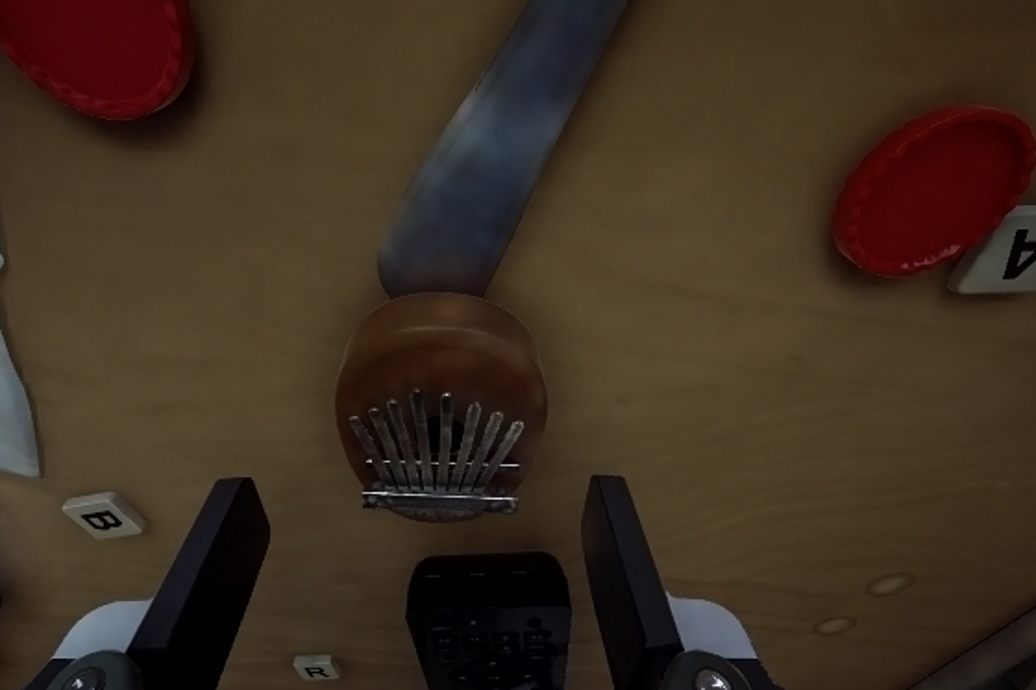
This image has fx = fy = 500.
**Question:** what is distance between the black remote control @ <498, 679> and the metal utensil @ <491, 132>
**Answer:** 7.3 in

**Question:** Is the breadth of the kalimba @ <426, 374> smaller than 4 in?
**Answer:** Yes

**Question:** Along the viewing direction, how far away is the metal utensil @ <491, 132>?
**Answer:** 3.6 in

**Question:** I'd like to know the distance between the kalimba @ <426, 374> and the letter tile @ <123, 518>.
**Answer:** 5.0 in

